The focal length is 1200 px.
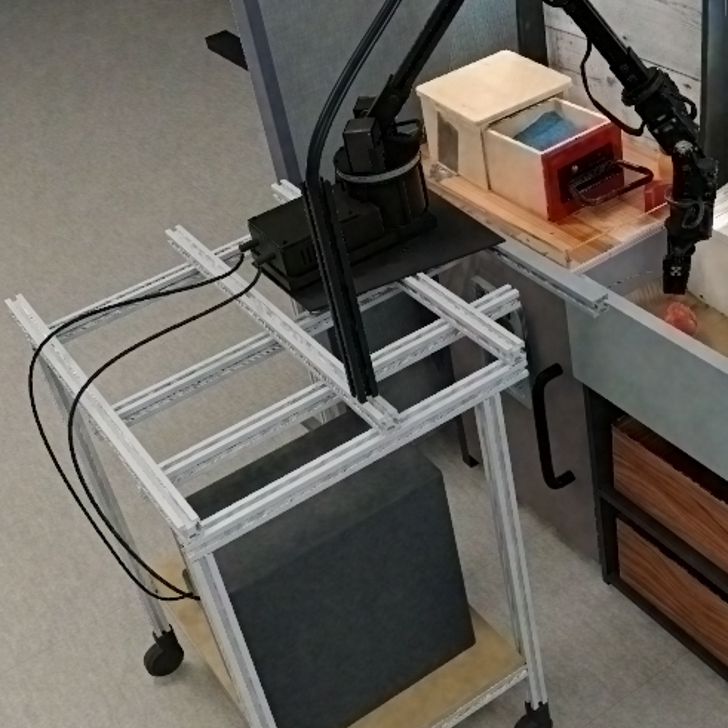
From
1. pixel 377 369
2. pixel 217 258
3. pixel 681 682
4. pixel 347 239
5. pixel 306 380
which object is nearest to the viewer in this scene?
pixel 377 369

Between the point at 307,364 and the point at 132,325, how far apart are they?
129.8 centimetres

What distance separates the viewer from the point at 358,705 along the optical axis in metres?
1.319

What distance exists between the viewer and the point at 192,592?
151.7 centimetres

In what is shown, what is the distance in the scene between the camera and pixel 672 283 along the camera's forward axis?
1.293 metres

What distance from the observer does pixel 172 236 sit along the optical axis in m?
1.434

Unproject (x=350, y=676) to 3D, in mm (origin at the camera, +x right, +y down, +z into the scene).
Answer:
(-14, 335, 1293)

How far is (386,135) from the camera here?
1287mm

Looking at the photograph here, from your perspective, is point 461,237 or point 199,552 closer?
point 199,552

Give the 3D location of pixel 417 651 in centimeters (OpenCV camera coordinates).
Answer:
(5.9, 31.9, 133.3)

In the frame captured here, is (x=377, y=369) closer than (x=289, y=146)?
Yes

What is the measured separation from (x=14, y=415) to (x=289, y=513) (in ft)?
3.851

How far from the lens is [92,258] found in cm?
268.3

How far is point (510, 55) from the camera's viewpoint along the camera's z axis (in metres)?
1.580

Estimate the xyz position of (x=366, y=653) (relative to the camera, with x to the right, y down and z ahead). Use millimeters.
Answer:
(4, 309, 1290)

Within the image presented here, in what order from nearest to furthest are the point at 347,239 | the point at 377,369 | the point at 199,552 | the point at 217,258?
the point at 199,552 → the point at 377,369 → the point at 347,239 → the point at 217,258

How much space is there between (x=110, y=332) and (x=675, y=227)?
1427 mm

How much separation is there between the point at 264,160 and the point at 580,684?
1.745 m

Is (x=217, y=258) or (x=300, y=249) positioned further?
(x=217, y=258)

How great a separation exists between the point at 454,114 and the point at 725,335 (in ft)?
1.407

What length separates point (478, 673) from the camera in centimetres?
135.4

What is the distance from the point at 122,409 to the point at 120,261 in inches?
58.80

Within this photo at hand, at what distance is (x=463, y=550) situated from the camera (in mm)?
1752
